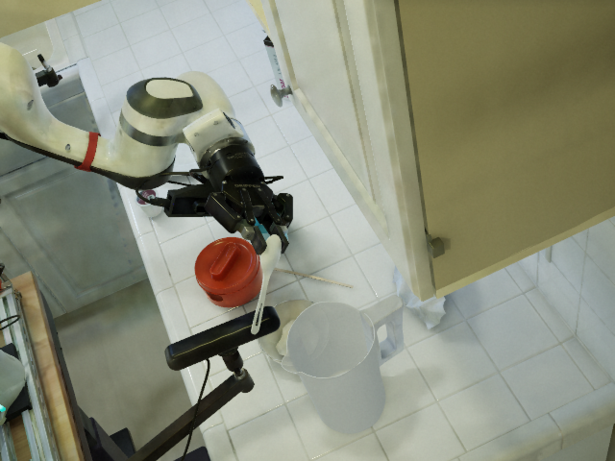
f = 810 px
Find the depth of the red lidded container @ 231,278.
(A) 363 cm
(B) 93 cm
(C) 231 cm
(D) 147 cm
(D)
Range to the white spoon @ 269,261?
(A) 170 cm
(B) 111 cm
(C) 73 cm
(D) 260 cm
(B)
Who is nearer to the camera, the cabinet door @ 346,113 or the white translucent plastic container @ 323,363?
(A) the cabinet door
(B) the white translucent plastic container
(A)
How far is the cabinet door @ 346,113 located from the white spoon @ 269,261?
(A) 23 cm
(B) 14 cm
(C) 37 cm
(D) 60 cm
(C)
Range to the point at 226,307?
(A) 20 cm
(B) 150 cm
(C) 77 cm
(D) 39 cm
(B)
Work out how much farther the point at 213,158 lies from the camera than the point at 435,209 does.
(A) 43 cm
(B) 83 cm
(C) 22 cm
(A)
How far from the camera would you say the point at 277,448 is?
(A) 233 cm
(B) 415 cm
(C) 131 cm
(C)
Report the depth difference of the point at 335,145 with respect to the point at 355,29.
(A) 47 cm
(B) 32 cm
(B)
